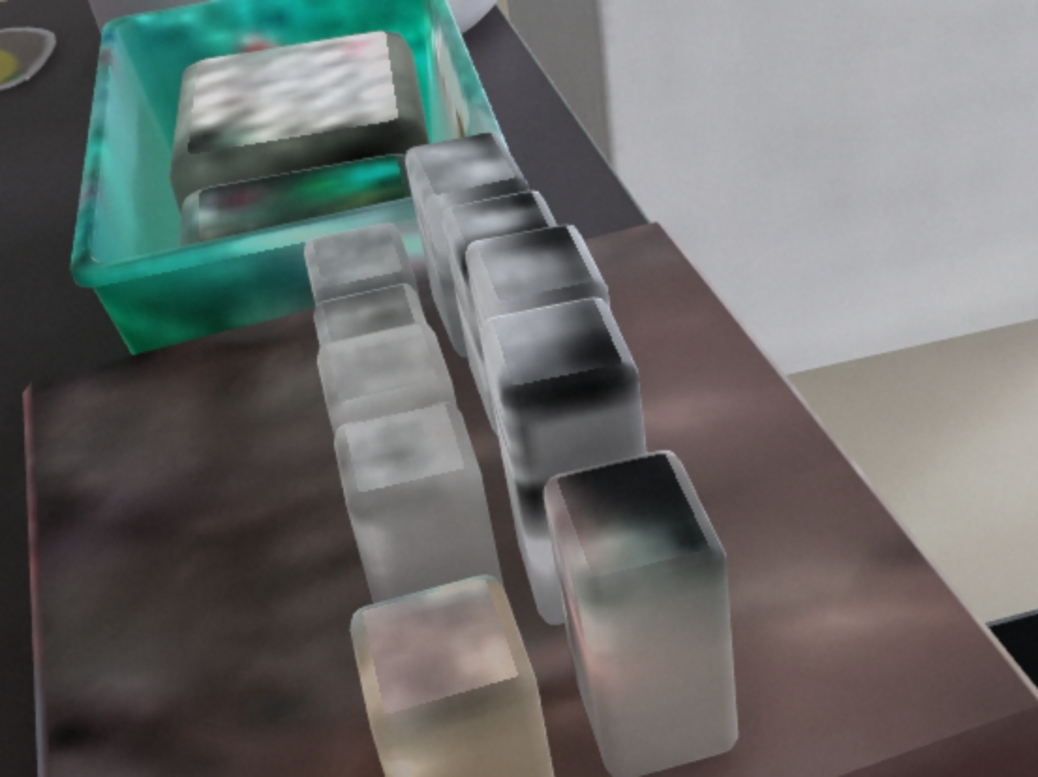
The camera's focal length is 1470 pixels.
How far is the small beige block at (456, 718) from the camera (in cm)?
17.4
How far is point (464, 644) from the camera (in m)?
0.183
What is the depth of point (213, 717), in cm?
21.5
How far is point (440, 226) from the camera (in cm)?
26.5
